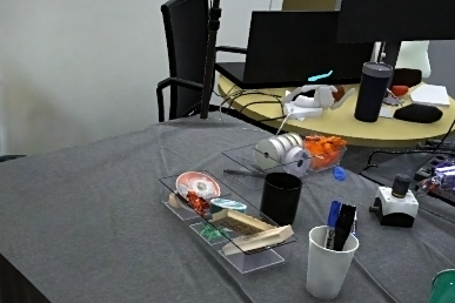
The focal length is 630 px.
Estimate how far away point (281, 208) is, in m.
1.335
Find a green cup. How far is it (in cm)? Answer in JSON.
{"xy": [449, 302], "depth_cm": 107.1}
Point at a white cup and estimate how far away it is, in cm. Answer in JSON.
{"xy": [329, 267], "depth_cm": 112.0}
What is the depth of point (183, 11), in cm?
247.3
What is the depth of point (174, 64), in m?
2.350
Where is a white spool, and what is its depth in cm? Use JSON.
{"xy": [274, 149], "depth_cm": 157.4}
